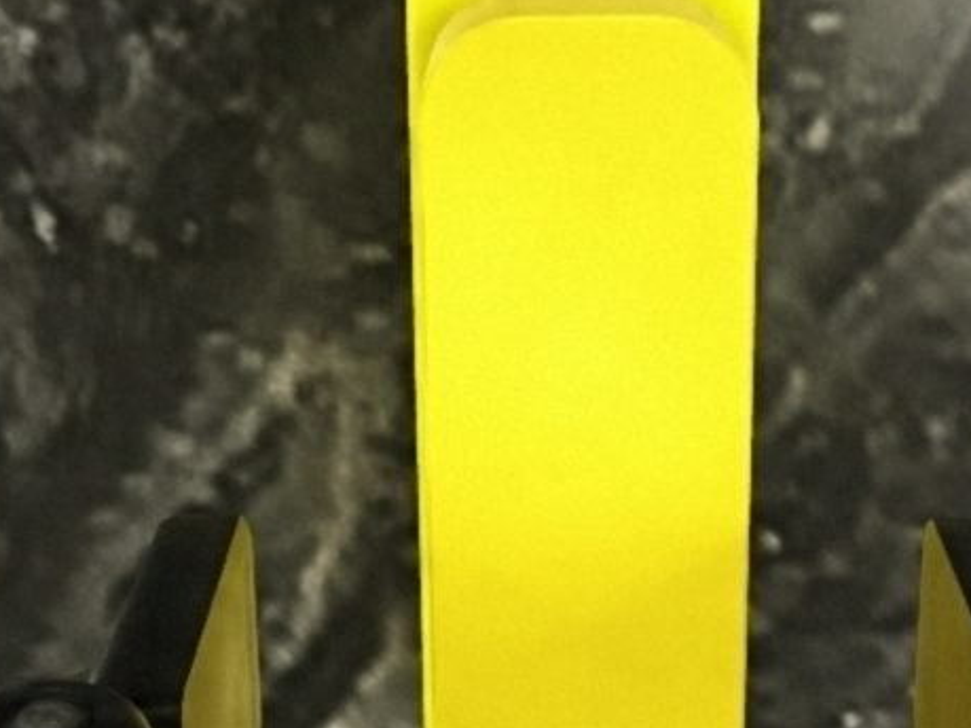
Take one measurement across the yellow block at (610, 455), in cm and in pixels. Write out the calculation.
True size ≈ 2.9 cm
Edge pixels: (416, 455), (750, 455)
Size in pixels = 750 - 416 = 334 px
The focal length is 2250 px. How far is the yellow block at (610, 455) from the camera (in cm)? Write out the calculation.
Distance = focal length · true size / size in pixels = 2250 · 2.9 / 334 = 19.5 cm
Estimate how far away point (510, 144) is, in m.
0.18
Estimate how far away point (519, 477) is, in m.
0.20
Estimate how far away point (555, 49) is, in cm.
18.3
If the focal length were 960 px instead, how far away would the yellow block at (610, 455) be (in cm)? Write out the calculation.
Distance = focal length · true size / size in pixels = 960 · 2.9 / 334 = 8.3 cm
